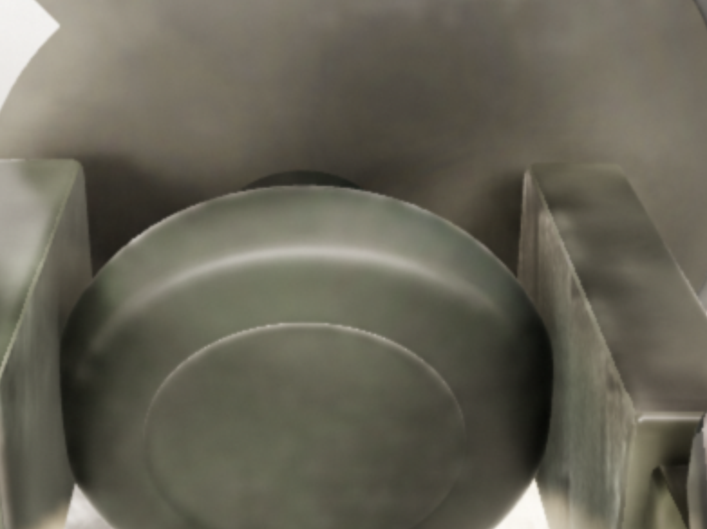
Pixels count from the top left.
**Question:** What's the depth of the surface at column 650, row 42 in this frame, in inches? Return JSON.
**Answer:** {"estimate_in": 4.1}

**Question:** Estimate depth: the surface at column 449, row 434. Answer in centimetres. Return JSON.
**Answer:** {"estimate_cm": 9.5}

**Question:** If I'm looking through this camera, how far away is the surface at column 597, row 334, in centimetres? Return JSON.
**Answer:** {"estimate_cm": 8.0}

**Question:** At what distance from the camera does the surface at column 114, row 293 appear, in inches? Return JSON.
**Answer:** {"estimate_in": 3.5}

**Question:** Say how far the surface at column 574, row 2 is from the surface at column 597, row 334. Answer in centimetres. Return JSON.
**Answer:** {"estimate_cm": 3.3}

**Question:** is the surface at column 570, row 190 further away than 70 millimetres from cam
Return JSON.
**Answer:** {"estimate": true}

